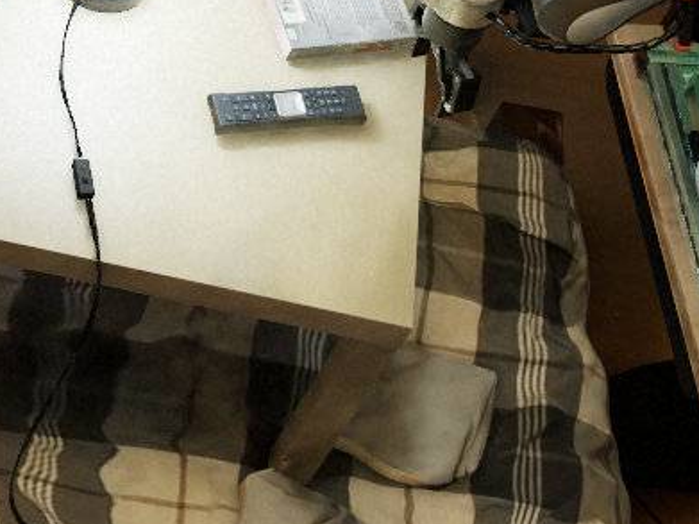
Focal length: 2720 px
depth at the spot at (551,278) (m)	3.8
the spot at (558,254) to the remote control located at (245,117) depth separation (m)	0.6
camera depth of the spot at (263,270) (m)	3.2
